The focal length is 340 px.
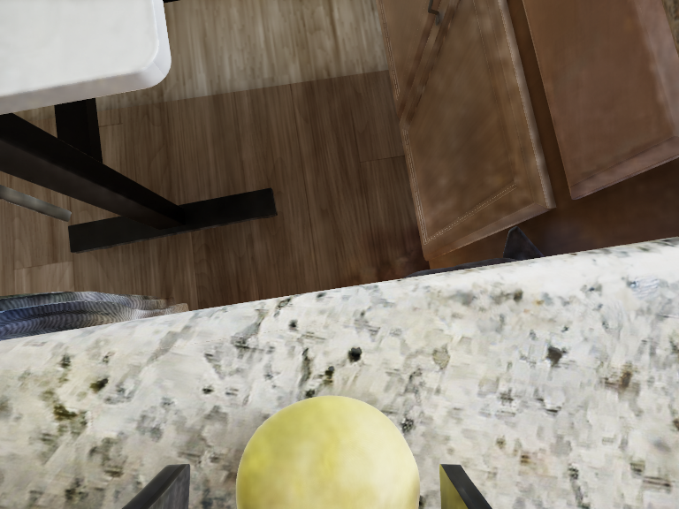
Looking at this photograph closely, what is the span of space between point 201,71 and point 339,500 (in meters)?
1.360

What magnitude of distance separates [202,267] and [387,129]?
2.470 ft

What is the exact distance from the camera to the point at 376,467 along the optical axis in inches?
4.13

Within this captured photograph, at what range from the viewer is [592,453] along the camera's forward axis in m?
0.155

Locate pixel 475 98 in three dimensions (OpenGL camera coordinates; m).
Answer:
(0.214, 0.247, -0.540)

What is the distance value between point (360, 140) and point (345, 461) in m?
1.122

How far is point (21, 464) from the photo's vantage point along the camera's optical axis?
15.5cm

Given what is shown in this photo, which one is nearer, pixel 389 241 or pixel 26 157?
pixel 26 157

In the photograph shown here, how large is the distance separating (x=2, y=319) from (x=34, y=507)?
0.251 m

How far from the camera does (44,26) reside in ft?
0.806

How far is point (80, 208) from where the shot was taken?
1.106 meters

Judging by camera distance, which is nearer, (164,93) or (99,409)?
(99,409)

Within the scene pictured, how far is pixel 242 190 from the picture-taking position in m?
1.113

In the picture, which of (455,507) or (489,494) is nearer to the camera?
(455,507)

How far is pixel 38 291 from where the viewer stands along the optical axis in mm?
1073

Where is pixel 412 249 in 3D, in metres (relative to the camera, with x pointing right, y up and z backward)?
(0.232, 0.015, -1.088)

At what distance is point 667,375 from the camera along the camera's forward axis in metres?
0.159
